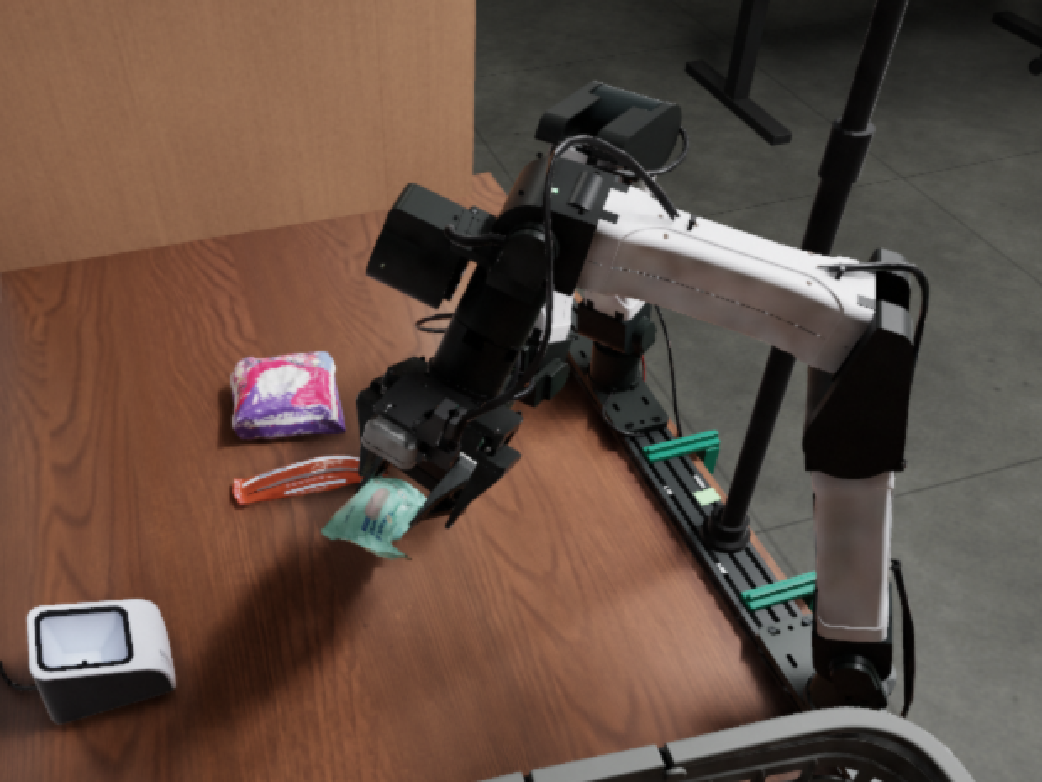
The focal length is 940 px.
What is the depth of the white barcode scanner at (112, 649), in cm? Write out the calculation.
Real size: about 13.8 cm
Endpoints: (30, 670), (167, 636)
Size in pixels = sqrt((167 - 30)^2 + (670 - 636)^2) = 141 px
Depth = focal length * real size / size in pixels = 940 * 13.8 / 141 = 92.0 cm
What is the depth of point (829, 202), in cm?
74.8
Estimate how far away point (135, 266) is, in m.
1.499
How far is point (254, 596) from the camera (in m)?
1.043
